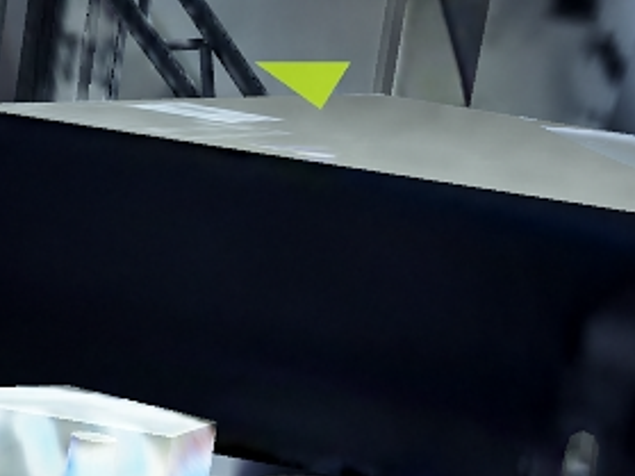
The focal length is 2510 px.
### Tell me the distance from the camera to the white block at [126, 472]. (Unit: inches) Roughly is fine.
17

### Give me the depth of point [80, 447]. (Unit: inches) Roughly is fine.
16

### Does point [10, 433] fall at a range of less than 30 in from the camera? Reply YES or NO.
YES

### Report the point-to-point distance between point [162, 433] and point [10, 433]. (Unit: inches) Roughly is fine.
1

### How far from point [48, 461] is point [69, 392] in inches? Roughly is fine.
1

